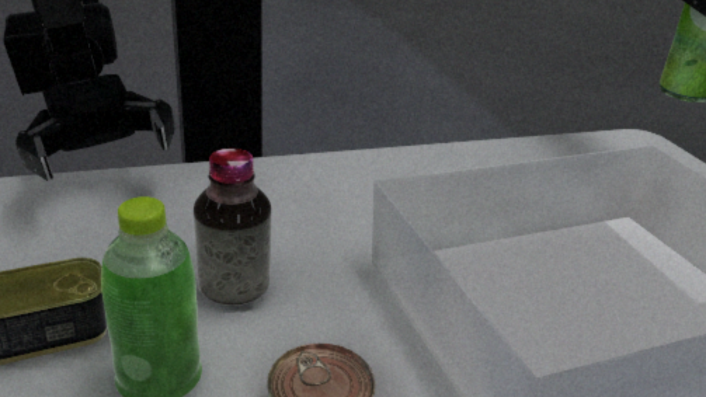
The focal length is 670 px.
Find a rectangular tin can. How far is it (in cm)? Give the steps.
Pixel: (35, 327)
Edge pixels: (26, 266), (42, 354)
Size in pixels = sqrt((42 - 26)^2 + (354 - 266)^2) = 89 px
True size ≈ 7.2 cm
Distance = focal length * true size / size in pixels = 670 * 7.2 / 89 = 54.2 cm
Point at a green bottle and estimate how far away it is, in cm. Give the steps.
Pixel: (169, 320)
Edge pixels: (106, 321), (197, 310)
Size in pixels = sqrt((197 - 106)^2 + (321 - 310)^2) = 92 px
True size ≈ 6.1 cm
Distance = focal length * true size / size in pixels = 670 * 6.1 / 92 = 44.4 cm
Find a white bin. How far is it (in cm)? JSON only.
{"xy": [541, 312], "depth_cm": 60.5}
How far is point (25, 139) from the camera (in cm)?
64.6
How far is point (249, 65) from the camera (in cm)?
121.5
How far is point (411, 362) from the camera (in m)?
0.55
